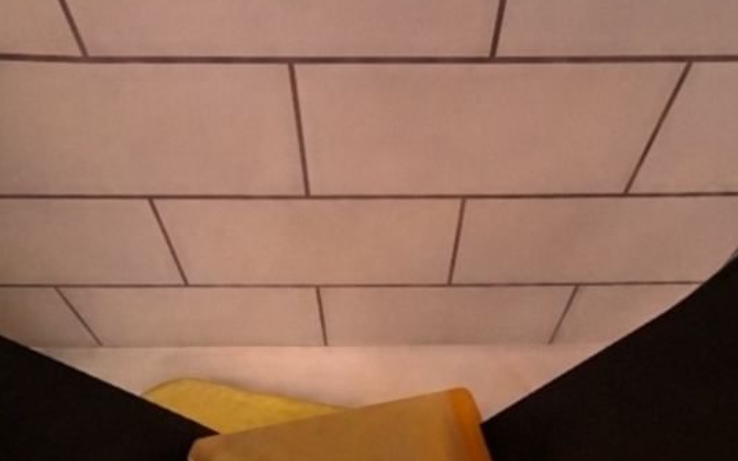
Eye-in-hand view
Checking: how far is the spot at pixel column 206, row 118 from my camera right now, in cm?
8.3cm.
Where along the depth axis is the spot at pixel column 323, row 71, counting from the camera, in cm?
7.8cm.
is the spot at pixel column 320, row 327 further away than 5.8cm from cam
Yes.
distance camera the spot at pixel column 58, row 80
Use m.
0.078m.
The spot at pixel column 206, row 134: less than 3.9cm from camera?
No.
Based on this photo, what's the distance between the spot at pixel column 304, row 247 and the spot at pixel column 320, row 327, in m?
0.041m.
